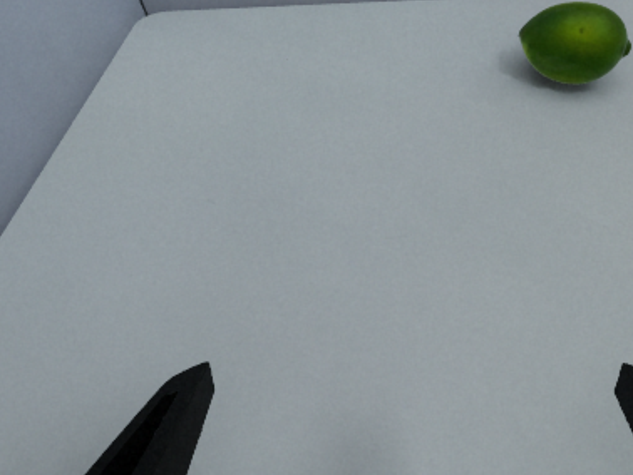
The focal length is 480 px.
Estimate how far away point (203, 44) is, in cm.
49.6
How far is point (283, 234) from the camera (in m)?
0.329
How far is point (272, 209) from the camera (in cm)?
34.4
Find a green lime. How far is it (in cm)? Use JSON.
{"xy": [588, 54], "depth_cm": 38.5}
